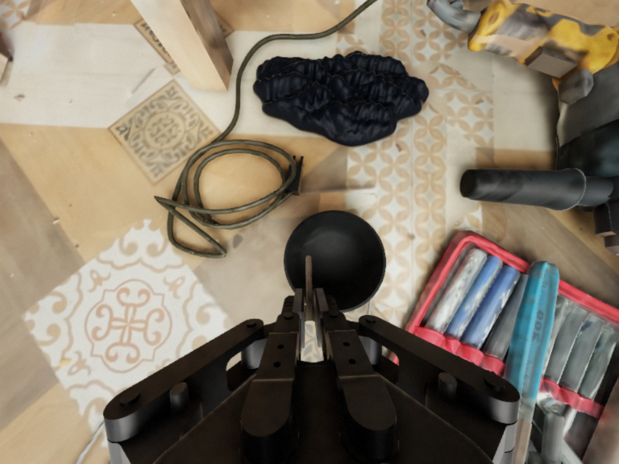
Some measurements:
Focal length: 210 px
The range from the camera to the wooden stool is 21.6cm.
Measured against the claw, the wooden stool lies left.
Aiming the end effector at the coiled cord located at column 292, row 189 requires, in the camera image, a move up.
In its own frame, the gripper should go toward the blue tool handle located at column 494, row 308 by 20.0cm to the right and 3.8cm down.
